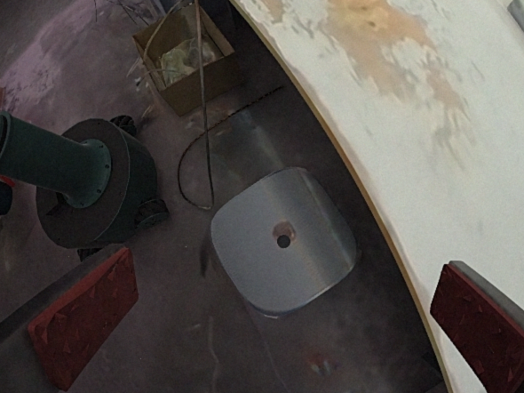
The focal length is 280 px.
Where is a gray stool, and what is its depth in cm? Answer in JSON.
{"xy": [259, 229], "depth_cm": 59.3}
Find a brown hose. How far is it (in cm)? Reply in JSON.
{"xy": [197, 1], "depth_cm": 40.3}
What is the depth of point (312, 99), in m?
0.260
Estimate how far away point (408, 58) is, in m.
0.255
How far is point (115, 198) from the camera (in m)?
0.806
